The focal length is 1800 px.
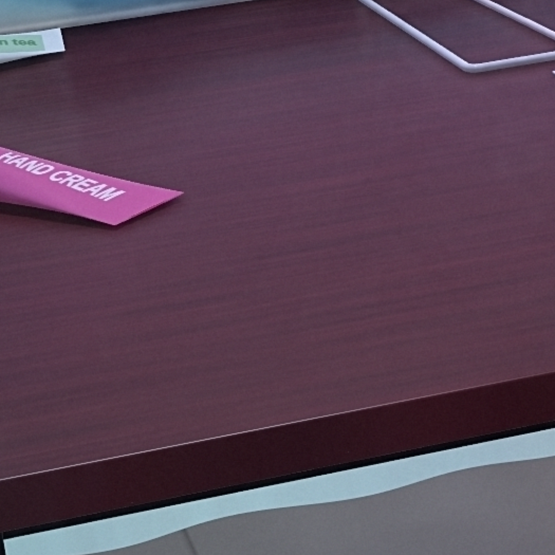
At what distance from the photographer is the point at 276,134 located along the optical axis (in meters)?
0.940

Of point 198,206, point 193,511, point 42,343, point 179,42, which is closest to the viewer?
point 42,343

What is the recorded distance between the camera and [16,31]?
1.195 meters

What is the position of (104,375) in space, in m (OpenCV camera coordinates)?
(-0.065, 0.037, 0.677)

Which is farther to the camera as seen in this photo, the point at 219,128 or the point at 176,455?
the point at 219,128

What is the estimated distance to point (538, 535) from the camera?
1.979 m

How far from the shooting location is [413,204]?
82.3cm

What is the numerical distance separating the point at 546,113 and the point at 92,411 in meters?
0.376

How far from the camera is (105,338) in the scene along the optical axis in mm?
709

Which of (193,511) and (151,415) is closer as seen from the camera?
(151,415)

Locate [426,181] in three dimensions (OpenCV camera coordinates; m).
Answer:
(0.070, -0.045, 0.852)

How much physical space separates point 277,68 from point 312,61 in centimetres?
2.2

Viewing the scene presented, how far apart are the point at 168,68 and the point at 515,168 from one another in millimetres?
296

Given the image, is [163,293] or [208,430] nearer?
[208,430]

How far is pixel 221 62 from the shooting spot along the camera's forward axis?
1.083 metres

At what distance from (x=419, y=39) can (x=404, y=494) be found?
1.080 metres

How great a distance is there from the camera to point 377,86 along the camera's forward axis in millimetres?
1008

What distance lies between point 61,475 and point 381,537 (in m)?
1.422

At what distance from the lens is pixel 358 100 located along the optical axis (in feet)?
3.229

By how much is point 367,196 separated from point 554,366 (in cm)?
20.8

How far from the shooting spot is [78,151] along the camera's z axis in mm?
942

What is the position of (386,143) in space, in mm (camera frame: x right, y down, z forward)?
(55, -68, 911)

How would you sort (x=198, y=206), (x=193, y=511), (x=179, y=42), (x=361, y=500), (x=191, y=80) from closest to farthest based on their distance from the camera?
(x=198, y=206) → (x=191, y=80) → (x=179, y=42) → (x=193, y=511) → (x=361, y=500)
